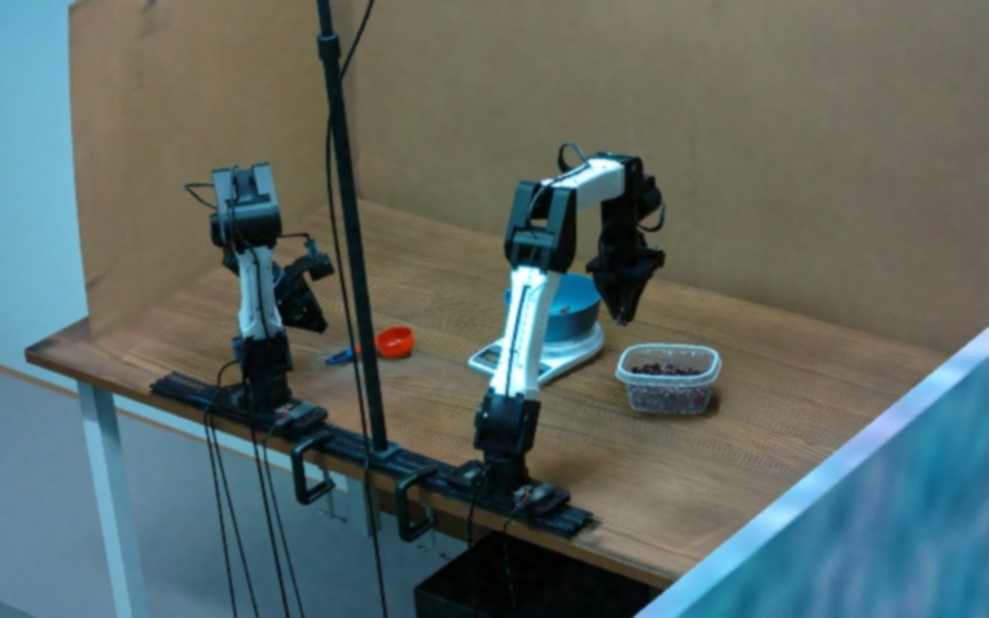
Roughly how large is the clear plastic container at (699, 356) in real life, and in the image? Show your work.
Physical size: about 15.8 cm
Edges: (618, 378), (716, 378)
Size in pixels = 716 - 618 = 98 px
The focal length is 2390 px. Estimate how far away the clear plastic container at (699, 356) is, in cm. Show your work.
Distance = focal length * physical size / size in pixels = 2390 * 15.8 / 98 = 385.3 cm
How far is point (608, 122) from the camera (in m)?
4.257
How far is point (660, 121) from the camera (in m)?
4.176
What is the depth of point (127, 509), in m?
4.412
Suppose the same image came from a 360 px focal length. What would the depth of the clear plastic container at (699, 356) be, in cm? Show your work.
Distance = focal length * physical size / size in pixels = 360 * 15.8 / 98 = 58.0 cm
